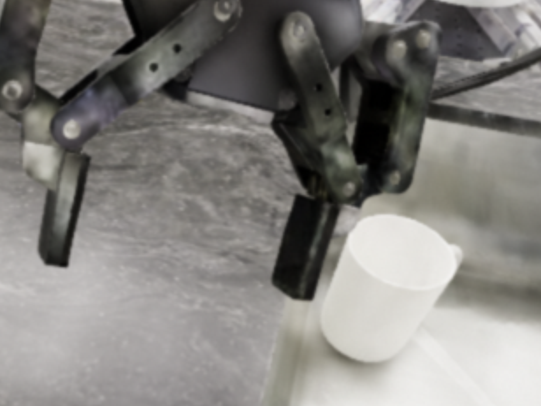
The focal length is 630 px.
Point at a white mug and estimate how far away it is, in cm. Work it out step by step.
Pixel: (378, 308)
Edges: (338, 349), (421, 224)
Size in the image = √((421 - 338)² + (349 - 224)²) = 150 px
True size ≈ 11.5 cm
Distance from the camera = focal length · true size / size in the image = 630 · 11.5 / 150 = 48.3 cm
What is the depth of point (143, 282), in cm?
35.1
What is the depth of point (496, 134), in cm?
51.2
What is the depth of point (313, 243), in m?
0.230
